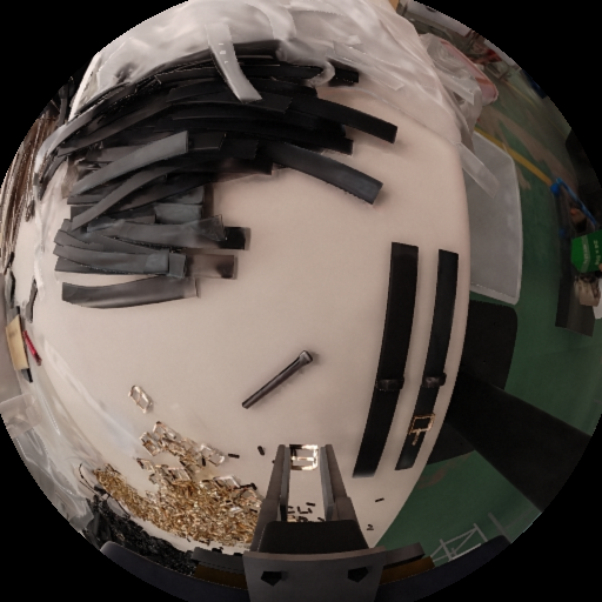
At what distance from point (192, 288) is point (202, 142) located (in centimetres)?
10.4

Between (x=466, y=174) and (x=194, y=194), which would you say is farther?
(x=466, y=174)

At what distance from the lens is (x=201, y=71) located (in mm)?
86

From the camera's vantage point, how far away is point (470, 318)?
51.3cm

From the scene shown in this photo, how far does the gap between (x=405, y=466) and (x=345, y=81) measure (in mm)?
371

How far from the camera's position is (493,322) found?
513 mm

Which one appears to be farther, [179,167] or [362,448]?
[362,448]

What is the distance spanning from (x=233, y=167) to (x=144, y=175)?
74mm

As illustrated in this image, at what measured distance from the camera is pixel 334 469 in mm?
95

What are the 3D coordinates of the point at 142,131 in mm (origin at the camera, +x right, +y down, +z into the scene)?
(-142, -152, 120)

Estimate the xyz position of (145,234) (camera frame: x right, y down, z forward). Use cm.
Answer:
(-11.9, -5.1, 13.5)

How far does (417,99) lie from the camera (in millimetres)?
121

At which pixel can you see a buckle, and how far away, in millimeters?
(295, 447), 119 millimeters

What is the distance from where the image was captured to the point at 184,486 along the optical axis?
151 millimetres

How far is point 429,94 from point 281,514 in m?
0.349

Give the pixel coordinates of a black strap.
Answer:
(406, 273)

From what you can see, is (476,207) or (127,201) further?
(476,207)

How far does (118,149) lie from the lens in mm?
115

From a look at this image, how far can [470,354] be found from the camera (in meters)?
0.518
